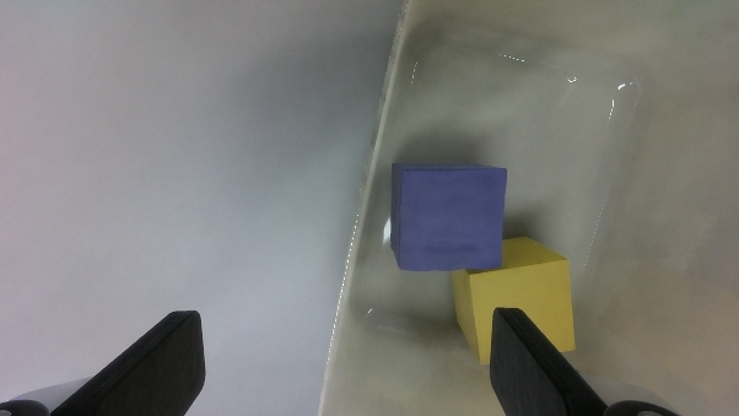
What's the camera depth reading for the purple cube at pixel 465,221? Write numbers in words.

Nine inches

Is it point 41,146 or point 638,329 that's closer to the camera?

Point 638,329

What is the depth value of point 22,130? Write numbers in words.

Eleven inches

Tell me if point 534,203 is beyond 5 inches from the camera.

Yep

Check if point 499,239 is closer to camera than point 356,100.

Yep

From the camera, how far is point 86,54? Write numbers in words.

Ten inches

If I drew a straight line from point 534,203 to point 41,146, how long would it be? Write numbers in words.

Fourteen inches

